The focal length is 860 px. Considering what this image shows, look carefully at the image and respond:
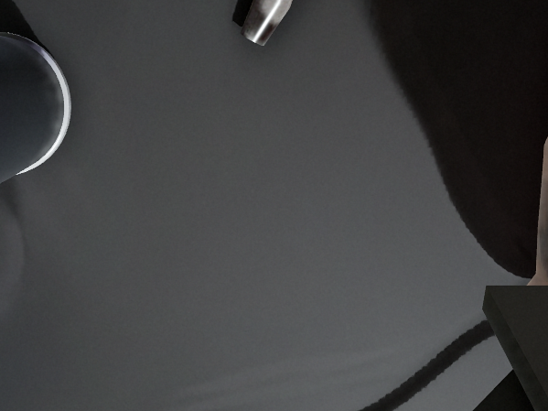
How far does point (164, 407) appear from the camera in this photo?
24.7 cm

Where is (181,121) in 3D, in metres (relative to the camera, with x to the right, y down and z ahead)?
(-0.025, -0.023, 0.234)

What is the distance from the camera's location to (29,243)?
239 millimetres

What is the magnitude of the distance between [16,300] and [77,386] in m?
0.031

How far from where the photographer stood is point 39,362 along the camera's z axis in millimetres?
245

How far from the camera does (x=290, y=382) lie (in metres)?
0.247

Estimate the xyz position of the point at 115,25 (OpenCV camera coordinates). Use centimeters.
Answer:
(-4.3, -4.9, 23.0)

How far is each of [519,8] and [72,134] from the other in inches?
4.90

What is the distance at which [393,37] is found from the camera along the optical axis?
0.761ft

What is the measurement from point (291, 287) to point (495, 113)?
7.3 cm

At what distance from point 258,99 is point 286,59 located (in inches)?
0.51

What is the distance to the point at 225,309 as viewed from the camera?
0.798ft

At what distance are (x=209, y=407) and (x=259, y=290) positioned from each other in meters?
0.038

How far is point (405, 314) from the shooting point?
244 mm

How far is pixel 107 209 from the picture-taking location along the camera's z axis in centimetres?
23.8

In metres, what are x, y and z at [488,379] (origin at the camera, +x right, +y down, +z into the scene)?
(0.060, 0.049, 0.248)

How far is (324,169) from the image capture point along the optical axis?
237mm

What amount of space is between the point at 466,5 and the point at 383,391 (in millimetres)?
109
